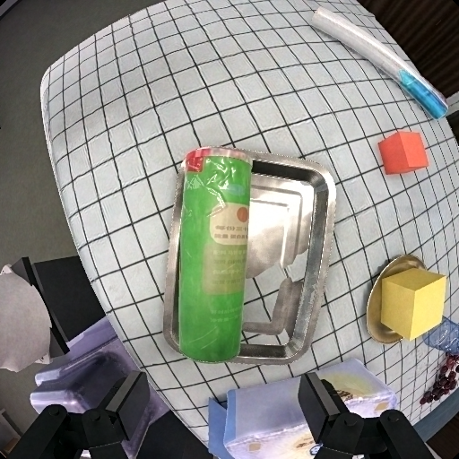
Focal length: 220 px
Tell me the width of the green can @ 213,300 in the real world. 6.2 cm
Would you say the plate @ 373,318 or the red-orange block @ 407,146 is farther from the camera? The plate
